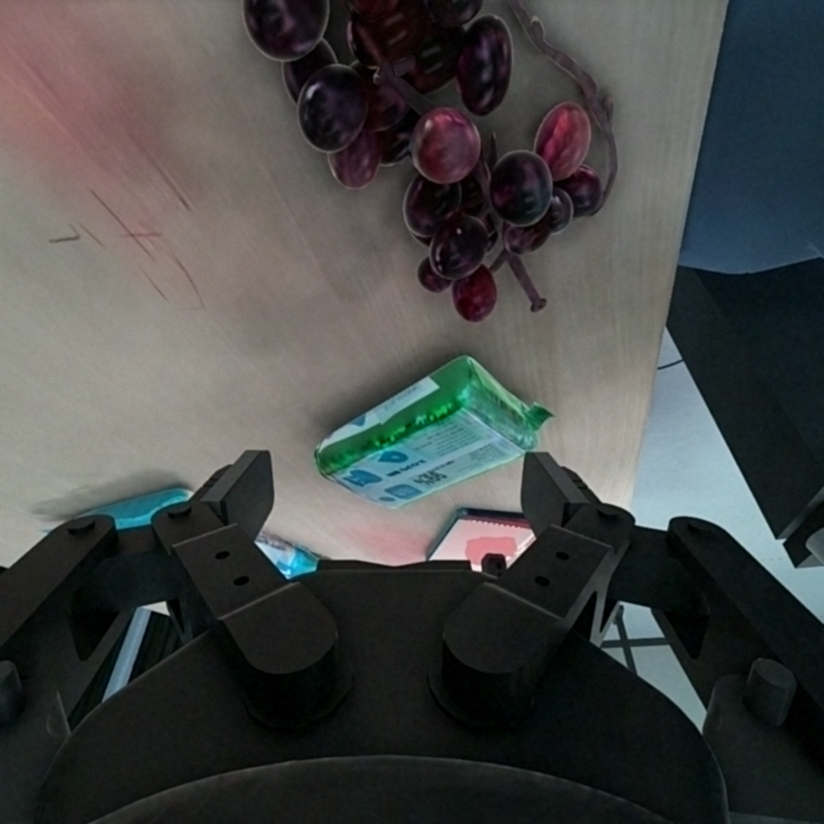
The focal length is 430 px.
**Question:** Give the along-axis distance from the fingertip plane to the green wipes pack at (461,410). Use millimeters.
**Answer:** 60 millimeters

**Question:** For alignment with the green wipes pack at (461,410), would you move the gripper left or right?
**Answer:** right

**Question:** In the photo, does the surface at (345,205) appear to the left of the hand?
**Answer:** yes

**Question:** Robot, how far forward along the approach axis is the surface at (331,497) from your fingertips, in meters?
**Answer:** 0.190 meters

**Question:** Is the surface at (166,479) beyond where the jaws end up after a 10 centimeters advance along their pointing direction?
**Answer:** yes

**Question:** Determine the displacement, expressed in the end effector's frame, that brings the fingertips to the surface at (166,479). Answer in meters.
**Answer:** left: 0.187 meters, down: 0.089 meters, forward: 0.174 meters

